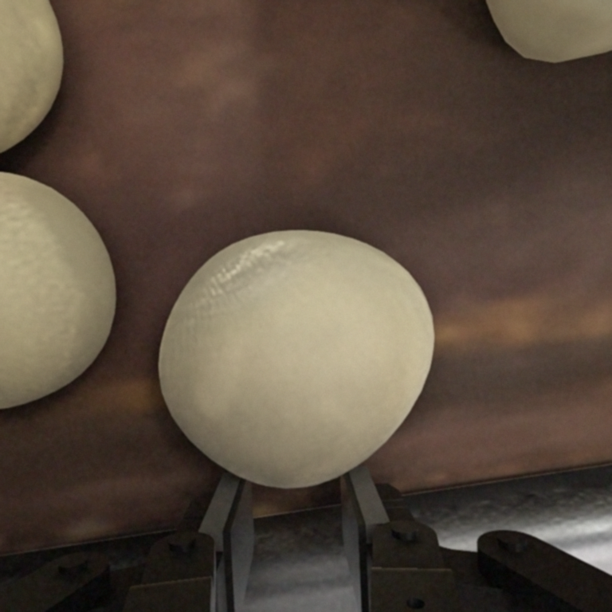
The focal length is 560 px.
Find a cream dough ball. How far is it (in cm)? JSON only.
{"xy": [340, 319], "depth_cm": 11.8}
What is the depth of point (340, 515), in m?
0.170
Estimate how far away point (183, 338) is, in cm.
12.4
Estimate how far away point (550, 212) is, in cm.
15.7
